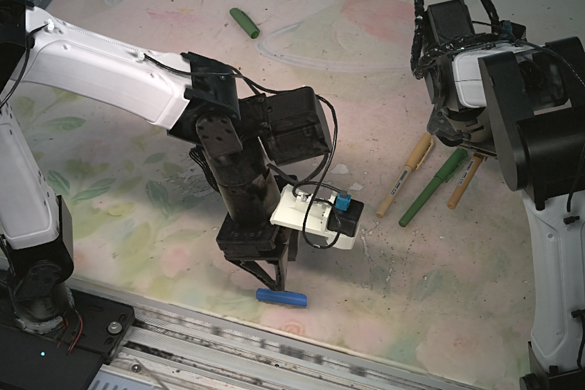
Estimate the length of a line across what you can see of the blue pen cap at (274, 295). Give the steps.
Actual size ≈ 5.8 cm
Endpoints: (256, 293), (307, 300)
Size in the image = √((307 − 256)² + (300 − 293)²) = 51 px
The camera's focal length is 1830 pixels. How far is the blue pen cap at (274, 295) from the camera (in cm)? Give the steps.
Depth = focal length × actual size / size in the image = 1830 × 5.8 / 51 = 208.1 cm
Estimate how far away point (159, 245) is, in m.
2.125
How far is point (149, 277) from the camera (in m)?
2.095
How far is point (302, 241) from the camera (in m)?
2.104
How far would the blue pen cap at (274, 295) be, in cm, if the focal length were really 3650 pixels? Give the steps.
Depth = focal length × actual size / size in the image = 3650 × 5.8 / 51 = 415.1 cm
